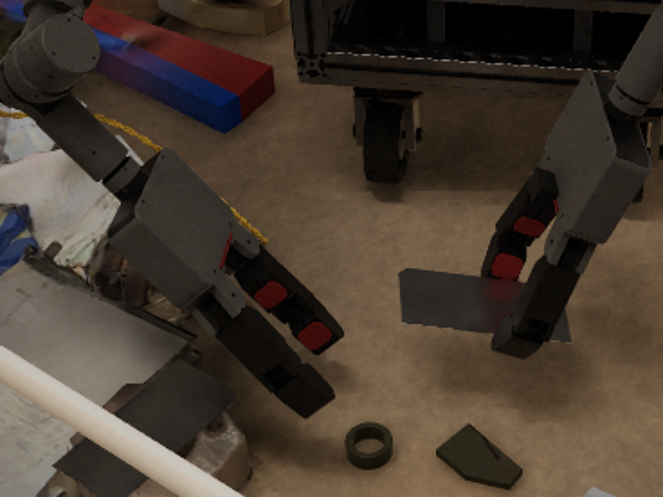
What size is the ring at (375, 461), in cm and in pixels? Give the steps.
Actual span ≈ 5.7 cm
Edge pixels: (368, 421), (368, 469)
Span in the image = 469 - 421 = 48 px
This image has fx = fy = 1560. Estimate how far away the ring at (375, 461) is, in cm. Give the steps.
Distance = focal length * actual span / span in the image = 1560 * 5.7 / 48 = 185.2 cm
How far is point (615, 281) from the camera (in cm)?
200.1
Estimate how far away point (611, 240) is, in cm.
206.4
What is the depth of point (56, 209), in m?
1.990
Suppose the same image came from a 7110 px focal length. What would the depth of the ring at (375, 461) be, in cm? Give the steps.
Distance = focal length * actual span / span in the image = 7110 * 5.7 / 48 = 844.3 cm
